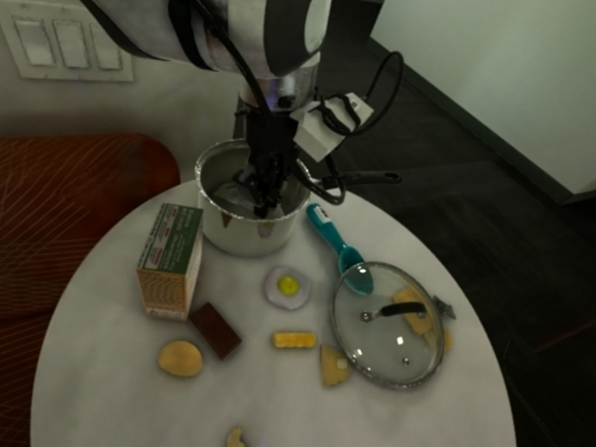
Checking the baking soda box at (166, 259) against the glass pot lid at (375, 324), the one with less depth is the baking soda box.
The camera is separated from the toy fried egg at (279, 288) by 44.5 cm.
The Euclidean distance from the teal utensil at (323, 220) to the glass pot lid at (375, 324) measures 18.0 cm.
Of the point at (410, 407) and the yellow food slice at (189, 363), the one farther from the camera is the point at (410, 407).
